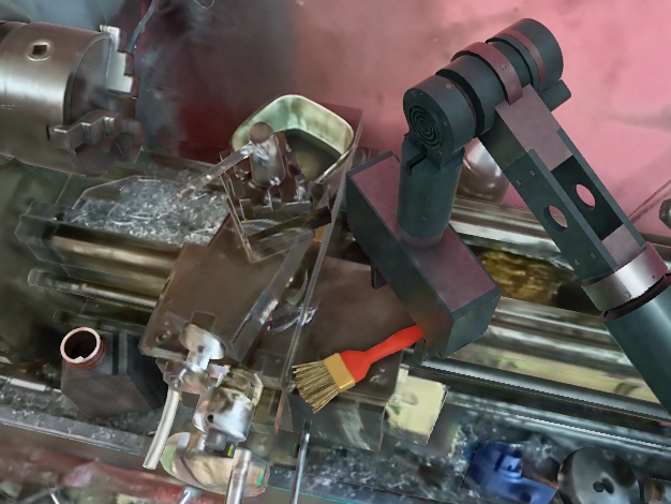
How far away does the red handled paint brush located at (321, 389) sit from the point where this was shot (cm)?
66.3
How far away does the point at (101, 147) sit from the point where this was shot (cm)?
70.2
Say the depth of the point at (477, 124). (Unit: cm)
40.3
What's the depth to the point at (650, 295) (cm)?
39.5
How far does the point at (645, 360) lie from the point of view of this shot (cm)?
39.0
How far away does the point at (664, 264) sit from the point where this was shot (cm)?
39.0
Find the distance between the point at (539, 151) and the camera. (Unit: cm)
39.2
Please estimate how far the red handled paint brush located at (321, 389) lies from the point at (101, 147). (Unit: cm)
33.0
